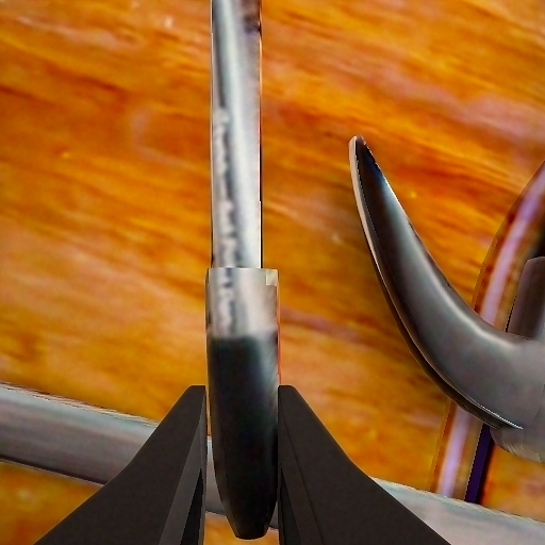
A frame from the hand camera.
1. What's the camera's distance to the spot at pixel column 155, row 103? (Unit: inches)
approx. 6.7in
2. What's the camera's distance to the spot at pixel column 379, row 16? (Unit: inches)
approx. 6.9in
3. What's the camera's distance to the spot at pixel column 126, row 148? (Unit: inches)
approx. 6.7in
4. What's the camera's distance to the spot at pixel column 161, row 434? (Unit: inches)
approx. 3.6in
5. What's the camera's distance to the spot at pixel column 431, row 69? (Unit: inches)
approx. 6.9in
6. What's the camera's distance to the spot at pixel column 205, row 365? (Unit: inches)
approx. 6.6in
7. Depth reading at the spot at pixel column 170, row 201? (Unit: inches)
approx. 6.7in
